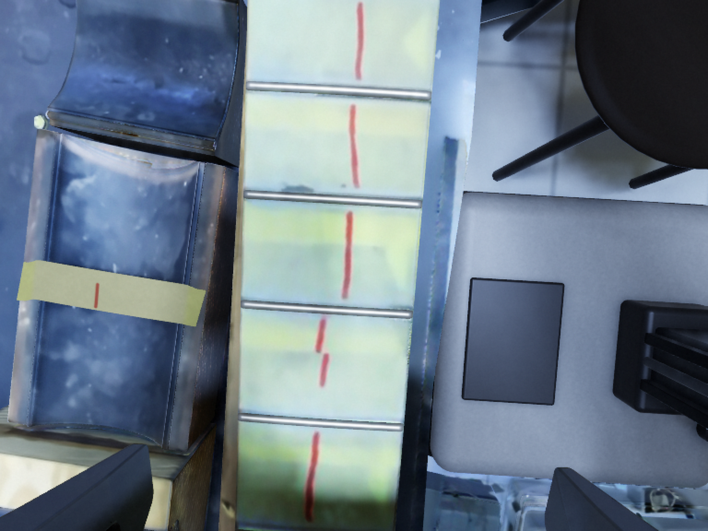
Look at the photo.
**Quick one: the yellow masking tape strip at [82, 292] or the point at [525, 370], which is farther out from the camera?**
the point at [525, 370]

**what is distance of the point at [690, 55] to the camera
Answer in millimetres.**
approx. 606 mm

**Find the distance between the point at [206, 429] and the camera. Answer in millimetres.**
approx. 236 mm

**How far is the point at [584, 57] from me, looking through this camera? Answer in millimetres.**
approx. 612 mm

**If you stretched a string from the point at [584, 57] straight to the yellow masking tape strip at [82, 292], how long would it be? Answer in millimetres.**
approx. 598 mm

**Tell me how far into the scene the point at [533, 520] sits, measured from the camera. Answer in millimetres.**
approx. 974 mm

